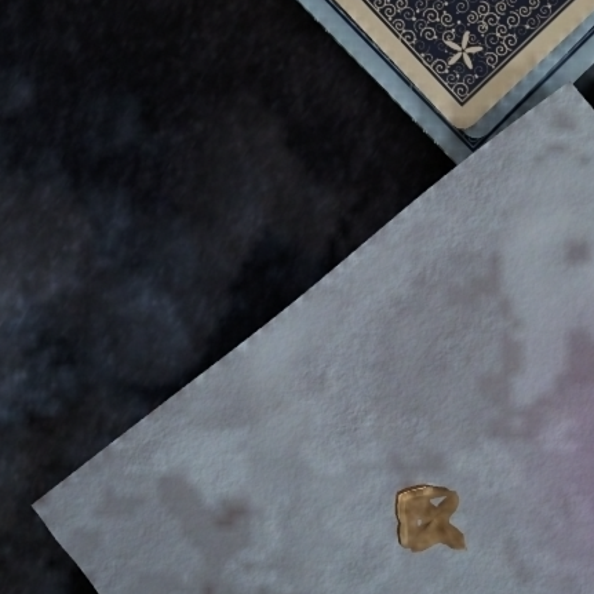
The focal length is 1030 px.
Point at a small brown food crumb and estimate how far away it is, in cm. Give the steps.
Location: (410, 538)
Edges: (428, 485), (432, 545)
Size in pixels = √((432 - 428)² + (545 - 485)²) = 60 px
Real size ≈ 1.5 cm
Distance = focal length · real size / size in pixels = 1030 · 1.5 / 60 = 25.8 cm
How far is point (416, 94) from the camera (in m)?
0.246
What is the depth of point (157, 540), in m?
0.247
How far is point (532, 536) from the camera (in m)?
0.247
